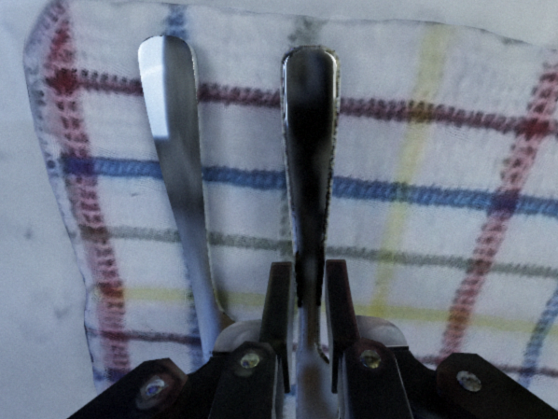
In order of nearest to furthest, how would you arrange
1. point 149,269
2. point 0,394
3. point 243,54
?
1. point 243,54
2. point 149,269
3. point 0,394

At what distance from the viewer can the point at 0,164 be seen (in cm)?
13.3

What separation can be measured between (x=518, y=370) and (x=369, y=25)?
0.579ft

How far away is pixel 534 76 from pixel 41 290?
0.228m

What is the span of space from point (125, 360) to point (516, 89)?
213 millimetres

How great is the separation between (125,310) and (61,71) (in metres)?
0.101

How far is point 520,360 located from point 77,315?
226mm

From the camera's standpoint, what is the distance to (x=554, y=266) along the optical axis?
119mm

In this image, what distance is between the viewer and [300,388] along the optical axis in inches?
4.75

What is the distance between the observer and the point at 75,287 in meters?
0.148

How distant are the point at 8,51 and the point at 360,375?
6.20 inches

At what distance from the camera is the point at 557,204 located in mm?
111

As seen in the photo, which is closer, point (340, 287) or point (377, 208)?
point (340, 287)

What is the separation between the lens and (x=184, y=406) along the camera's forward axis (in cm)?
5.9

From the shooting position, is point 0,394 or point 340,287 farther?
point 0,394

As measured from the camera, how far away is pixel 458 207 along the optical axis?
0.115 meters

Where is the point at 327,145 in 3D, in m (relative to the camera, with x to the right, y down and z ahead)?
(0.015, -0.019, 0.089)

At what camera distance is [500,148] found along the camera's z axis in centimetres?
10.7

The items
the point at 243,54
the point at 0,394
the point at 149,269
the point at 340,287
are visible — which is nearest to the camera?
the point at 340,287

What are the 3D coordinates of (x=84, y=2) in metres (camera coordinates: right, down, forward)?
(-0.063, -0.068, 0.109)

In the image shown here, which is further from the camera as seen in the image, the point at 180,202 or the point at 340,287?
the point at 180,202

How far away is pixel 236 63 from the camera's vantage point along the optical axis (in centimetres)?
11.0

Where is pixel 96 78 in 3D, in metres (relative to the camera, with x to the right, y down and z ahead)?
(-0.065, -0.046, 0.116)
